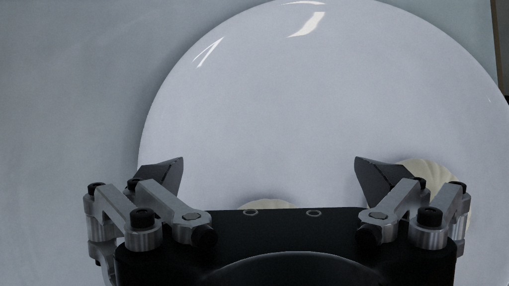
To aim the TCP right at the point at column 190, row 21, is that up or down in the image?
up

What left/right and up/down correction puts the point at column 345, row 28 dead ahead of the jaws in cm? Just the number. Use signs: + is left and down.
-7.7, -6.1

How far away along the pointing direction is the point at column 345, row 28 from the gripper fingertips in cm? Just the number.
19.9

